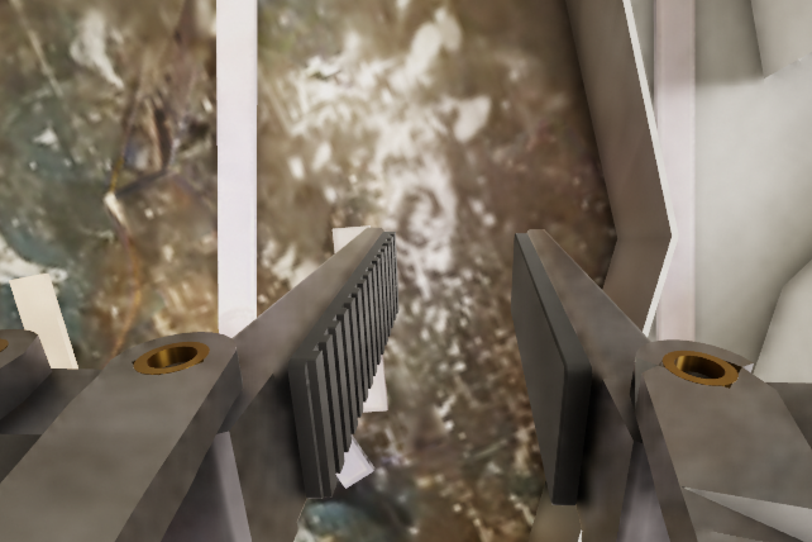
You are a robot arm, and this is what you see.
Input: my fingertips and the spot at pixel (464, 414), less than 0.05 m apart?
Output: no
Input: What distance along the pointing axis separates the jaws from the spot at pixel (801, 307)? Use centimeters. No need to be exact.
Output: 6 cm
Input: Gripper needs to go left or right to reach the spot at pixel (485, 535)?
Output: right
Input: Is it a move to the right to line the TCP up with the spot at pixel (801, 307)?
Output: yes
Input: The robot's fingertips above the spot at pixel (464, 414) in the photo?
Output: yes
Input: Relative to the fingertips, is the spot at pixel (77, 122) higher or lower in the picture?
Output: higher
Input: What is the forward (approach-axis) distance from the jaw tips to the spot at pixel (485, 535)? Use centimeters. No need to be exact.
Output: 5 cm
